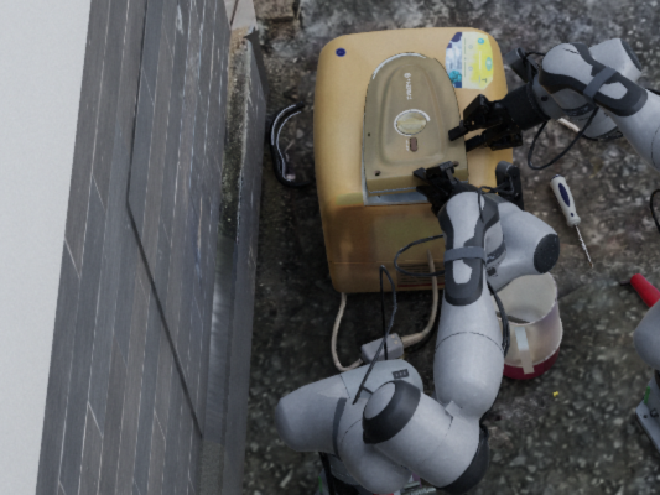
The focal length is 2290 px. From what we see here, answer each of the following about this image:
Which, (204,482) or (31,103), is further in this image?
(204,482)

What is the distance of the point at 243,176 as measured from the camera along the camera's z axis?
429.8 centimetres

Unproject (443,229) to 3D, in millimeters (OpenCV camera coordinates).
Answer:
(186, -29, 3738)

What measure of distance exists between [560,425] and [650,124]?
748mm

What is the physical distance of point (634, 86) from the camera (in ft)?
12.169

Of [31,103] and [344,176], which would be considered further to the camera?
[344,176]

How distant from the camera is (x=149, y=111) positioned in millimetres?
3511

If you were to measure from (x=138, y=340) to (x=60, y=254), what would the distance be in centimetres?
54.4

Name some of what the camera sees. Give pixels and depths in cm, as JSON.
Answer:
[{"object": "white cable", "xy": [396, 343], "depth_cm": 425.9}]

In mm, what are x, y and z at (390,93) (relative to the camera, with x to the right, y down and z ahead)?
(110, -280, 4168)

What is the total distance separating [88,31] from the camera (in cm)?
309.1

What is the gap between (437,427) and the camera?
11.464 ft

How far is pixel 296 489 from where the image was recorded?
164.18 inches

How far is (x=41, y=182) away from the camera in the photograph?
2.786 m

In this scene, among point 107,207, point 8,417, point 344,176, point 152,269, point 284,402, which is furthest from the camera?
point 344,176

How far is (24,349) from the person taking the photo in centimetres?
267.9

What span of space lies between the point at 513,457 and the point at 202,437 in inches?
23.25

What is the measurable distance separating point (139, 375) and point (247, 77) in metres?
1.125
